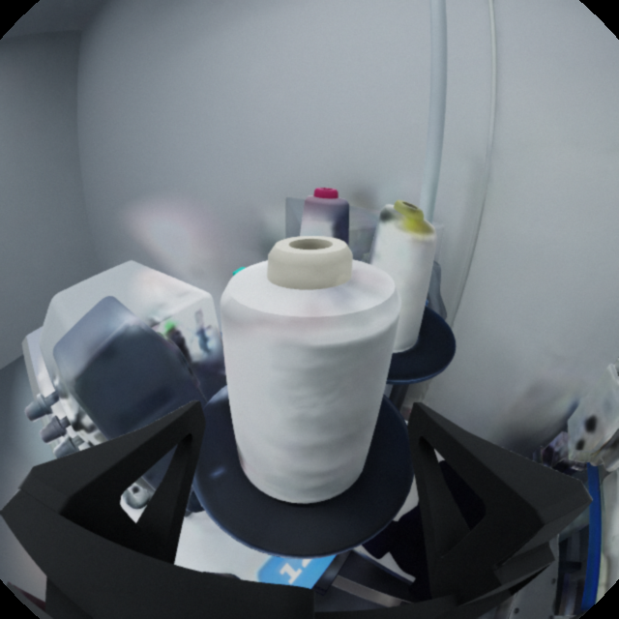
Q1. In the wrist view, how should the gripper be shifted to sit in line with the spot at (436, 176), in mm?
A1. right 127 millimeters; up 114 millimeters

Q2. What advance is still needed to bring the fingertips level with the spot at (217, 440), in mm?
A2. 25 millimeters

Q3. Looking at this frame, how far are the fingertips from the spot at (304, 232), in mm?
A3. 265 millimeters

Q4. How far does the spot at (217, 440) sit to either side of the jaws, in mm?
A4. left 56 millimeters

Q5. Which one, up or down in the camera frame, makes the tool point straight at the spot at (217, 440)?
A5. down

